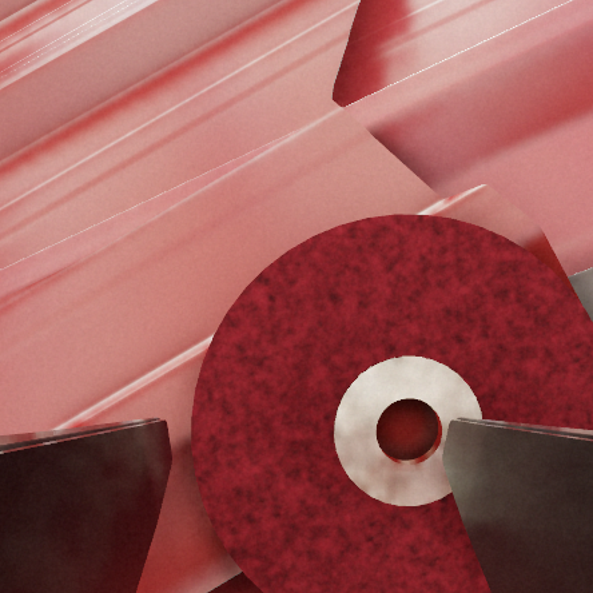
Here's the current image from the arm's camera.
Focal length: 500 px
Determine whether the spot at pixel x=63, y=221 is positioned farther from the camera than the cutting disc at pixel x=445, y=305.
yes

Is the spot at pixel x=406, y=557 or is the spot at pixel x=339, y=40 the farther one from the camera?
the spot at pixel x=339, y=40

How far from the camera would you say the spot at pixel x=171, y=130 is? (Unit: inches)
The depth is 9.9 inches.

Which is closest to the camera between the spot at pixel x=218, y=542 and the spot at pixel x=54, y=374?
The spot at pixel x=218, y=542, by the look of it.

What is the distance between the camera and the spot at pixel x=63, y=452? (Unit: inches)
Roughly 2.2 inches from the viewpoint.

